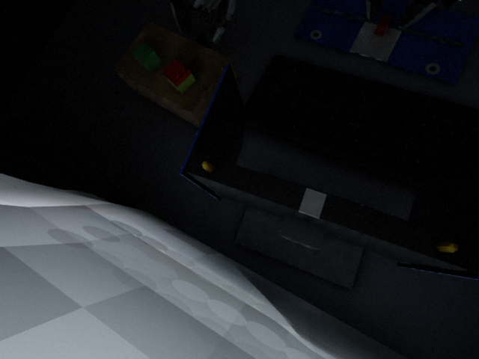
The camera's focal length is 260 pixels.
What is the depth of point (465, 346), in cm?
33.6
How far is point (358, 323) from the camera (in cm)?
36.4
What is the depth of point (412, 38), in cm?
44.4
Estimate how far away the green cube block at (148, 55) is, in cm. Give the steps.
Real span ≈ 3.0 cm
Endpoints: (140, 63), (154, 51)
Apparent span = √((154 - 140)² + (63 - 51)²) = 18 px
Depth = focal length × real span / apparent span = 260 × 3.0 / 18 = 43.3 cm
